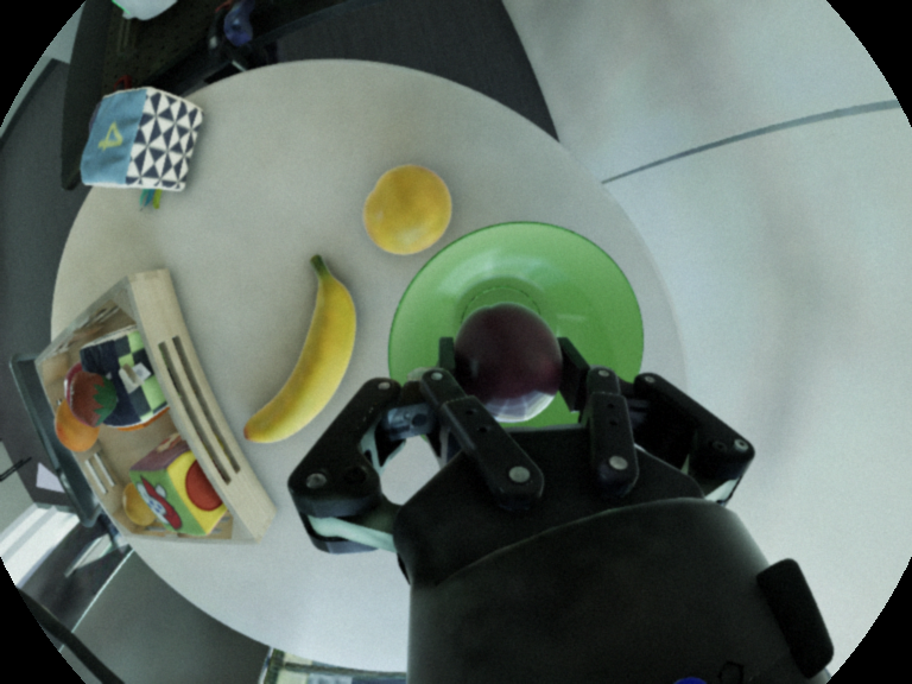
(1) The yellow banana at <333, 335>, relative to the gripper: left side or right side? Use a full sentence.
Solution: For alignment with the yellow banana at <333, 335>, the direction of travel is left.
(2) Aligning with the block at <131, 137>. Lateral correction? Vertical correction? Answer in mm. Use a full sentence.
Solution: Getting the TCP in line with the block at <131, 137> takes 260 millimetres to the left and 155 millimetres up.
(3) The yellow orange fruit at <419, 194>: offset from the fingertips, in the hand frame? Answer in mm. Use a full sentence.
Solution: The move that takes the tool tip to the yellow orange fruit at <419, 194>, in its own frame, is 43 millimetres to the left, 78 millimetres up and 55 millimetres forward.
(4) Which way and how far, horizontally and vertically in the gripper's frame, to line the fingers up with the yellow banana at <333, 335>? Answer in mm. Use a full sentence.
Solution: The alignment correction needed for the yellow banana at <333, 335> in the gripper's own frame is 108 millimetres to the left and 15 millimetres down.
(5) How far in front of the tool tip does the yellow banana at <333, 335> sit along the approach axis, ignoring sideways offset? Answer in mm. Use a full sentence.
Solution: In the gripper's forward direction, the gap from the tips to the yellow banana at <333, 335> measures 62 millimetres.
